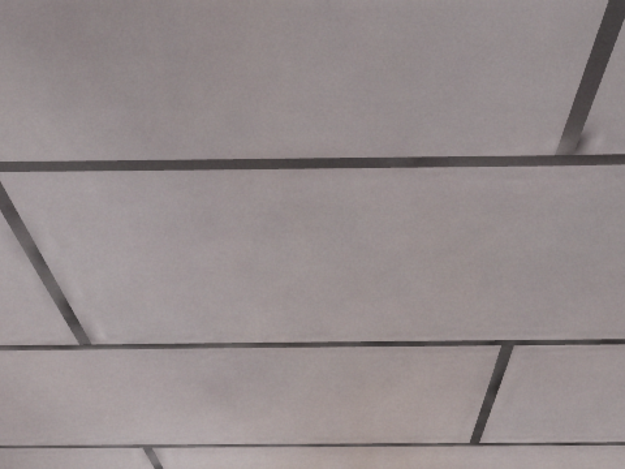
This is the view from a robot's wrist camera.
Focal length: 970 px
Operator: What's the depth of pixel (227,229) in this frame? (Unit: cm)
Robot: 9.1 centimeters
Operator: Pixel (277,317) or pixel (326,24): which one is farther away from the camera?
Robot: pixel (277,317)
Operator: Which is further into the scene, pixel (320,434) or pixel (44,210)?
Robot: pixel (320,434)
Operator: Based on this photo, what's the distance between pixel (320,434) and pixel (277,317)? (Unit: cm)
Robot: 4.0 centimeters
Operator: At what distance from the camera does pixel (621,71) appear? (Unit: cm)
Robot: 7.1 centimeters
